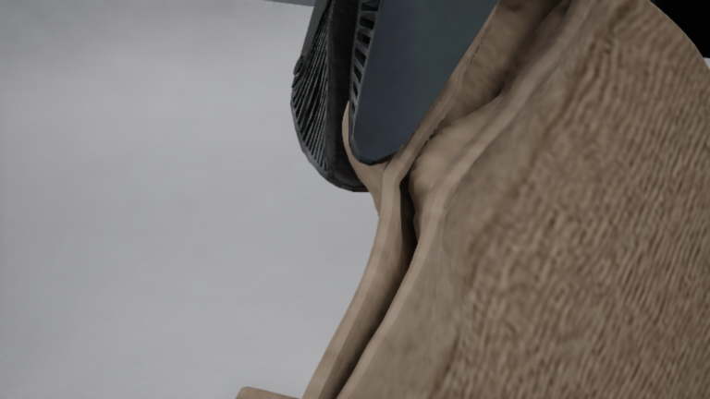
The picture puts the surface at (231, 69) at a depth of 78 centimeters.
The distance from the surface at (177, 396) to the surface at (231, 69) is 17 centimeters.
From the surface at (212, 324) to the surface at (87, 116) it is 13 centimeters.
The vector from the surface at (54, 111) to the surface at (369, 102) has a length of 38 centimeters.
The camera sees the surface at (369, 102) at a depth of 41 centimeters.
